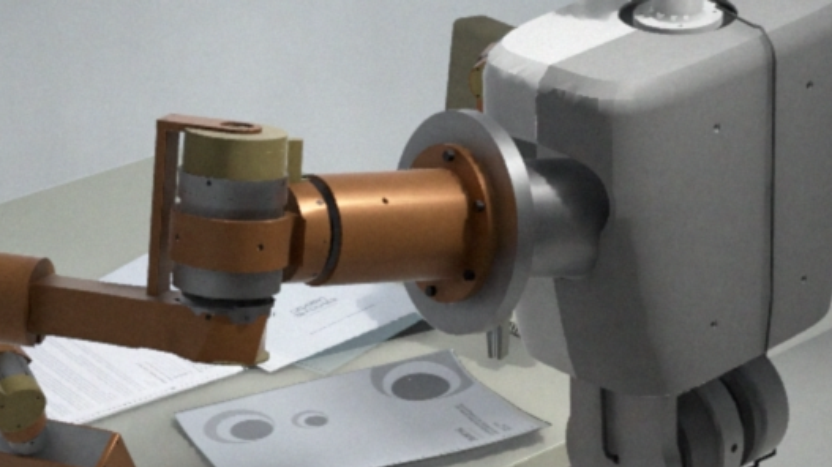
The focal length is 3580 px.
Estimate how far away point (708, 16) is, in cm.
272.5
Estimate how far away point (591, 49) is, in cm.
267.0
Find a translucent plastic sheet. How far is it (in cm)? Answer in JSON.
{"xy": [330, 355], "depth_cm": 361.5}
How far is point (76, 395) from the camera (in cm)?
355.2
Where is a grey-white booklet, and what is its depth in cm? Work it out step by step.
Pixel: (452, 403)
Endpoints: (207, 457), (494, 391)
Size in pixels = sqrt((494 - 207)^2 + (457 - 391)^2) = 294 px
Physical size: about 30.0 cm
Distance from the camera = focal length * physical size / size in pixels = 3580 * 30.0 / 294 = 365.3 cm
